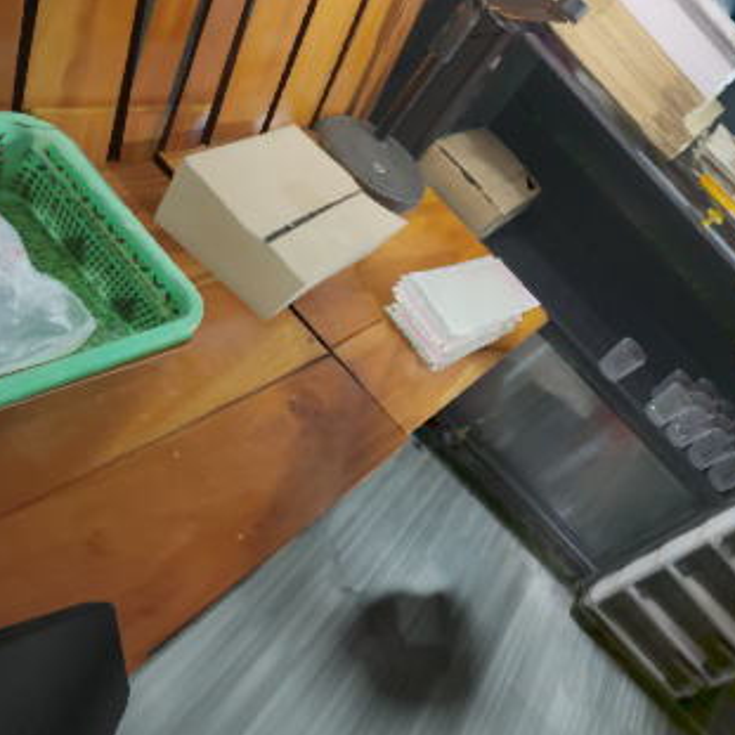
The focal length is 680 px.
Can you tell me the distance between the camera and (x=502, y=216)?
106.3cm

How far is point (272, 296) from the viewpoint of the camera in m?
0.71

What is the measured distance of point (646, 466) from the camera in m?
1.11

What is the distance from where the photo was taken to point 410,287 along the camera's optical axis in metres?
0.81

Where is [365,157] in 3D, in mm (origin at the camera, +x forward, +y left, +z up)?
(967, -7, 292)

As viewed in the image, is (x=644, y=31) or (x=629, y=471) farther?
(x=629, y=471)

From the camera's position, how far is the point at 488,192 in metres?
1.07

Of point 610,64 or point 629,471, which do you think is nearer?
point 610,64

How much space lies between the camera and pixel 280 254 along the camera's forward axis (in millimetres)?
687

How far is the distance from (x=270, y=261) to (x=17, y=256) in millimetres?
205

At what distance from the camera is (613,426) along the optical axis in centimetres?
111.1

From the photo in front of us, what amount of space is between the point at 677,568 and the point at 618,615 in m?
0.18

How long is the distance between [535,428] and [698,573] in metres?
0.38

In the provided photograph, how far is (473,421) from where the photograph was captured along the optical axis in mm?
1268

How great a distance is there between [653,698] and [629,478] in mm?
501

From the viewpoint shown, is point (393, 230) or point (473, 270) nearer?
point (393, 230)

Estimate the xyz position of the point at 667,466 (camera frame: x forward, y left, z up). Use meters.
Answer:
(1.091, -0.520, -0.171)
